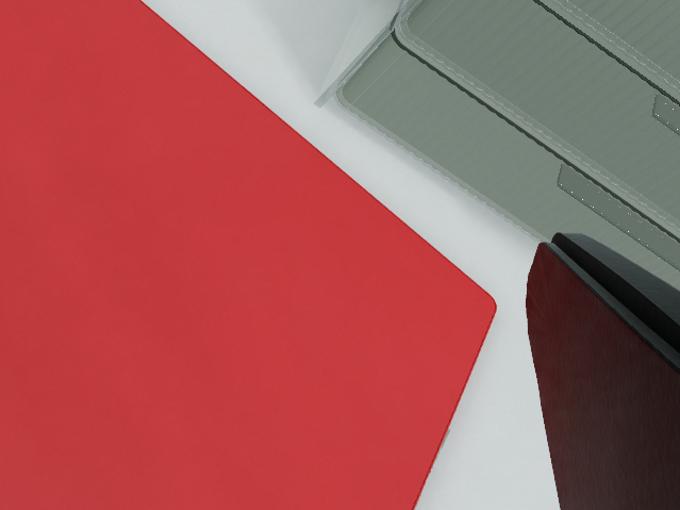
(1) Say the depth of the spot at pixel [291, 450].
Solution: I'd say 376 mm.
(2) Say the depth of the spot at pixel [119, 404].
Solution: I'd say 348 mm.
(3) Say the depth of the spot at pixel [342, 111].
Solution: I'd say 482 mm.
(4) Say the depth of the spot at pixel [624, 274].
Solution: I'd say 131 mm.
